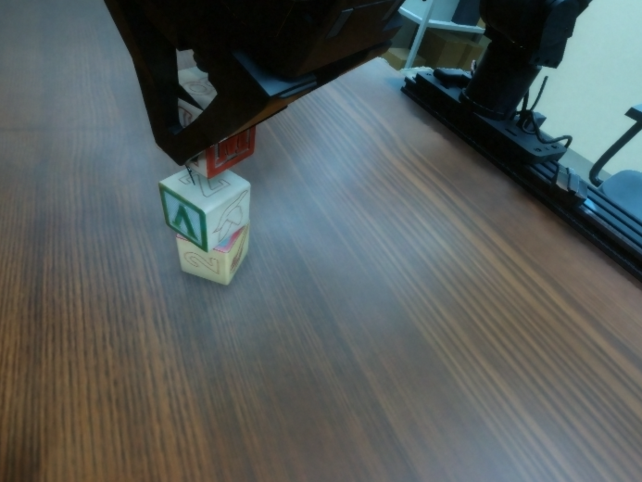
(1) How far is the cream block seen at column 195, row 260 away from the surface at column 522, row 179 in metres? Return JSON.
Solution: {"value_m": 0.336}
(2) How far is the surface at column 606, row 318 away from the surface at column 462, row 401 in metres? Return JSON.
Solution: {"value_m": 0.154}
(3) How far is the surface at column 32, row 183 away from the surface at column 299, row 206 in metres? Return JSON.
Solution: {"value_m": 0.171}
(4) How far is the surface at column 215, row 86 away from the surface at column 283, row 14 in metres? Return JSON.
Solution: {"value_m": 0.037}
(5) What is the distance between the camera and the surface at column 32, row 183 in metres? Return JSON.
Solution: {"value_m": 0.214}
(6) does the camera sit more than 0.12m from the surface at column 606, row 318
Return JSON.
Solution: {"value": true}
(7) Would the cream block seen at column 195, row 260 be farther from the viewpoint than the surface at column 299, row 206? Return JSON.
Solution: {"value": false}
(8) What's the distance to the surface at column 462, row 401 from the camera position in metres? Return JSON.
Solution: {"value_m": 0.172}
